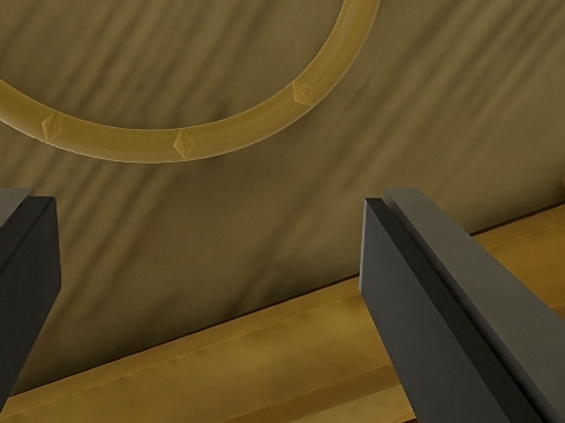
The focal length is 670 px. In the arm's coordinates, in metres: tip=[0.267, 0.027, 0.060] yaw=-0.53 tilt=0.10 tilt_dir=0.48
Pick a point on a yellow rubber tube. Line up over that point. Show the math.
Yellow rubber tube: pixel (275, 114)
Going straight down, the gripper lands at: (193, 123)
Offset right in the picture ≈ 0.021 m
Offset up in the picture ≈ 0.003 m
Picture right, in the arm's axes = (cos(yaw), sin(yaw)) = (cos(-0.53), sin(-0.53)) = (0.863, -0.506)
Picture up, in the arm's axes = (-sin(yaw), cos(yaw)) = (0.506, 0.863)
Move = offset right × picture right + offset up × picture up = 0.021 × (0.863, -0.506) + 0.003 × (0.506, 0.863) = (0.020, -0.008) m
Target = tip + move = (0.267, 0.027) + (0.020, -0.008) = (0.287, 0.019) m
Length of the move = √(0.020² + (-0.008)²) = 0.022 m
Lined up before moving (within 0.02 m)? 0.022 ≥ 0.02, so no
